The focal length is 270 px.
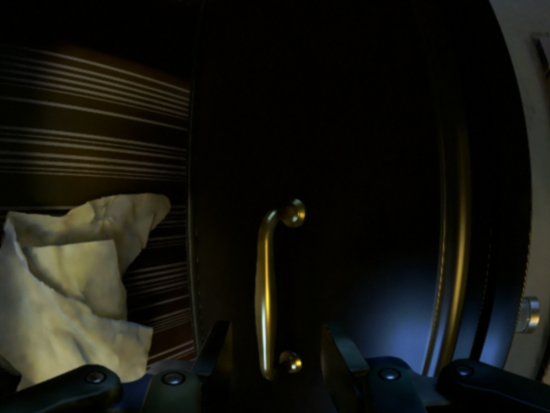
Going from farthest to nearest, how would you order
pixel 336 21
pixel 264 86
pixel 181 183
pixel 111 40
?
pixel 181 183, pixel 111 40, pixel 264 86, pixel 336 21

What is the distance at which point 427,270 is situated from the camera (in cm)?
11.3

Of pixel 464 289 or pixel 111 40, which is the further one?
pixel 111 40

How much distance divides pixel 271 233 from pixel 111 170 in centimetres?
28.6

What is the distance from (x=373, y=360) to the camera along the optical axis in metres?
0.065

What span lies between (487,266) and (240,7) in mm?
247

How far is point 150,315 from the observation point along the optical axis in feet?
1.156

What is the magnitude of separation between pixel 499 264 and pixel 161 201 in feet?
1.256

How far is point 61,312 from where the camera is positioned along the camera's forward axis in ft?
0.608

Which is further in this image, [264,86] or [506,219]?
[264,86]

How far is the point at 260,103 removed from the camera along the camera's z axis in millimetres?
166

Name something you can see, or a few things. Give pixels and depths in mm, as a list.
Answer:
- white cloth (38, 266): 184 mm

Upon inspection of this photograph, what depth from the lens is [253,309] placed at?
0.562 feet

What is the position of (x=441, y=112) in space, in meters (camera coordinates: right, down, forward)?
(0.082, -0.046, 0.108)

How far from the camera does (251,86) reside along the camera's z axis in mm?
170

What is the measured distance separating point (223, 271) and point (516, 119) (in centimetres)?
19.8

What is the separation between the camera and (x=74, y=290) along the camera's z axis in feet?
0.676

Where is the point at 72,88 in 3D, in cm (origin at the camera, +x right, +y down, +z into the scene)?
(-25.6, -14.9, 24.8)
